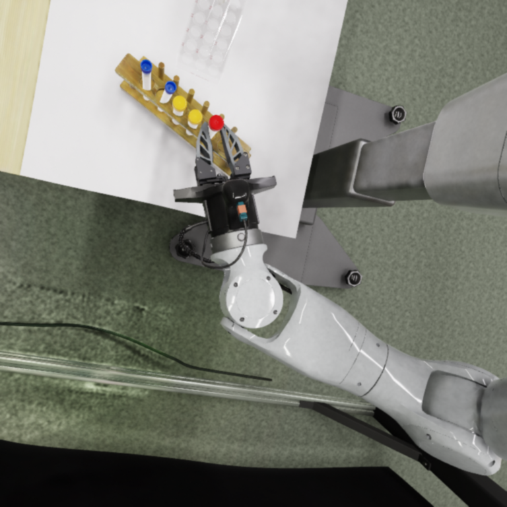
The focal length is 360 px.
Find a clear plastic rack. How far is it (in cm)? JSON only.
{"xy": [205, 54], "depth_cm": 64.8}
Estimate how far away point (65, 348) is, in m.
1.209
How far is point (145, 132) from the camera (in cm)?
64.1
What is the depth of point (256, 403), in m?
1.411
